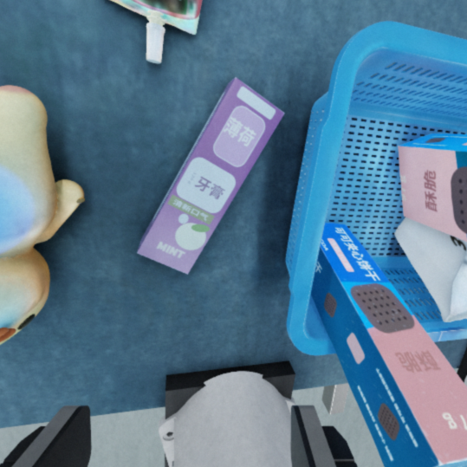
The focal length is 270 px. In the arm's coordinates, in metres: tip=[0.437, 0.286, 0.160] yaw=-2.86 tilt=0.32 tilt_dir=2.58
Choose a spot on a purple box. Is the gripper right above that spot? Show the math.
Purple box: at (213, 179)
Spot straight below the gripper: (182, 231)
Error right in the image ~ 0.031 m
Error up in the image ~ 0.048 m
Image right, in the arm's axes = (cos(yaw), sin(yaw)) = (cos(-2.86), sin(-2.86)) = (-0.961, -0.278)
Image up, in the arm's axes = (-sin(yaw), cos(yaw)) = (0.278, -0.961)
Move = error right * image right + error up * image up = 0.031 * (-0.961, -0.278) + 0.048 * (0.278, -0.961) = (-0.016, -0.055) m
New position = tip + move = (0.437, 0.286) + (-0.016, -0.055) = (0.421, 0.231) m
Length of the move = sqrt((-0.016)**2 + (-0.055)**2) = 0.057 m
Lined up (within 0.02 m)? 0.057 >= 0.02, so no
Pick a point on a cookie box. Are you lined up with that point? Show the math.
Cookie box: at (437, 439)
Spot straight below the gripper: (182, 231)
Error right in the image ~ 0.133 m
Error up in the image ~ -0.071 m
Image right, in the arm's axes = (cos(yaw), sin(yaw)) = (cos(-2.86), sin(-2.86)) = (-0.961, -0.278)
Image up, in the arm's axes = (-sin(yaw), cos(yaw)) = (0.278, -0.961)
Move = error right * image right + error up * image up = 0.133 * (-0.961, -0.278) + (-0.071) * (0.278, -0.961) = (-0.148, 0.031) m
New position = tip + move = (0.437, 0.286) + (-0.148, 0.031) = (0.289, 0.317) m
Length of the move = sqrt((-0.148)**2 + 0.031**2) = 0.151 m
Lined up (within 0.02 m)? 0.151 >= 0.02, so no
